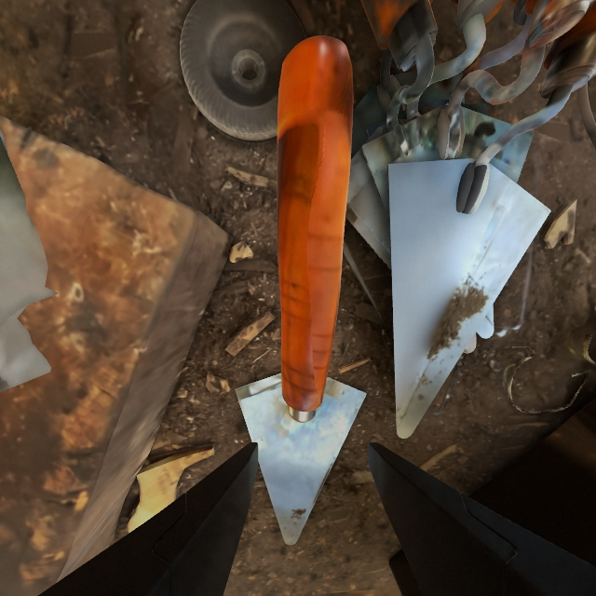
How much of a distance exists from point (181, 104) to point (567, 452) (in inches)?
18.17

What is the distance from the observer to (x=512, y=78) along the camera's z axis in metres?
0.158

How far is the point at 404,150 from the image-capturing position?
13.5 cm

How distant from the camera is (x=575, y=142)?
0.557 ft

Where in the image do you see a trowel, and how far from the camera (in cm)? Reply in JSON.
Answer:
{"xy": [314, 142], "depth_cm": 6.5}

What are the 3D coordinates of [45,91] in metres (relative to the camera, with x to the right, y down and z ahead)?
(-0.200, -0.164, 0.143)

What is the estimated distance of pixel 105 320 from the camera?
101 millimetres

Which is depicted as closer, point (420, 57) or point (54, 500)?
point (420, 57)

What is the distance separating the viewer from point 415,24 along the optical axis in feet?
0.279

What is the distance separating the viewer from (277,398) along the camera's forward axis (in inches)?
7.26

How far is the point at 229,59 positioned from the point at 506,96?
0.603ft

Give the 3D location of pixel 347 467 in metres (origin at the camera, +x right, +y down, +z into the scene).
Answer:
(0.056, 0.192, 0.204)

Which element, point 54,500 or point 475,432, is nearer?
point 54,500

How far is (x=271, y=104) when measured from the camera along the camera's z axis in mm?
137

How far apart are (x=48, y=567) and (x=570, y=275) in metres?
0.473

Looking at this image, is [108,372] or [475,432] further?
[475,432]

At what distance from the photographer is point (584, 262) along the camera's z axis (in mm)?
179

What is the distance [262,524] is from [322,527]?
69 mm
